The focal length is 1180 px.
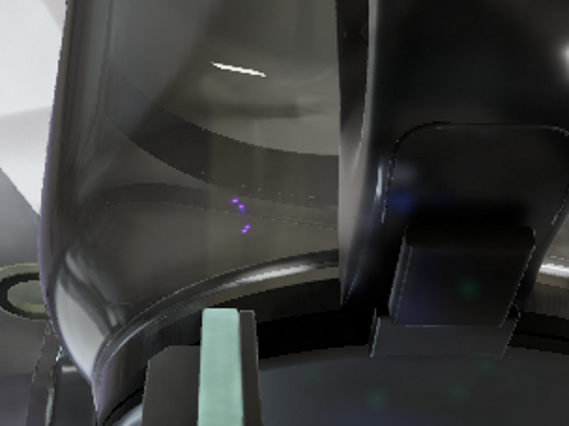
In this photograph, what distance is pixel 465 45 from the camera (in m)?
0.142

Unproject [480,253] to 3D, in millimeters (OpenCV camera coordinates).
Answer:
(26, 5, 160)

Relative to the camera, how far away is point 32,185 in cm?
42.6

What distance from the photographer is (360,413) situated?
0.203 metres

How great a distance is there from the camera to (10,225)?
692 mm

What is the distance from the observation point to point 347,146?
187 mm

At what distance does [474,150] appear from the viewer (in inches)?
5.87

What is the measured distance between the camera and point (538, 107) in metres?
0.146

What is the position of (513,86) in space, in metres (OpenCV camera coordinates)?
(0.028, -0.015, 0.144)

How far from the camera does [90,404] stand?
17.08 inches

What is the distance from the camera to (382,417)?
8.05 inches

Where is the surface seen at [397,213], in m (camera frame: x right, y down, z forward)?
(0.015, 0.000, 0.160)
